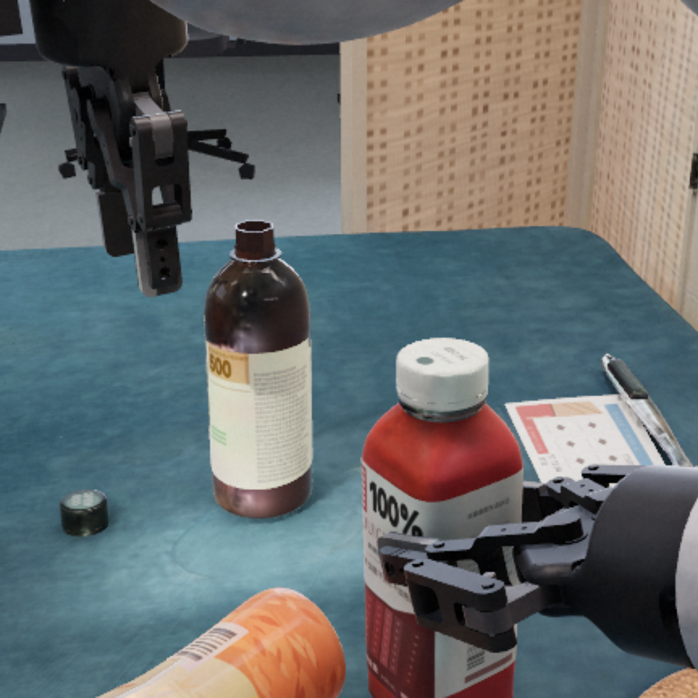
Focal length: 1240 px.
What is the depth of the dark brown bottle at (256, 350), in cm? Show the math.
True size ≈ 19.2 cm
Endpoints: (253, 219), (262, 518)
Size in pixels = √((262 − 253)² + (518 − 219)²) = 299 px
Depth = focal length × true size ÷ size in pixels = 1240 × 19.2 ÷ 299 = 79.6 cm
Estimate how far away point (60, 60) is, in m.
0.605
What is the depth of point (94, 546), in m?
0.775
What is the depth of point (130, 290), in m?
1.179
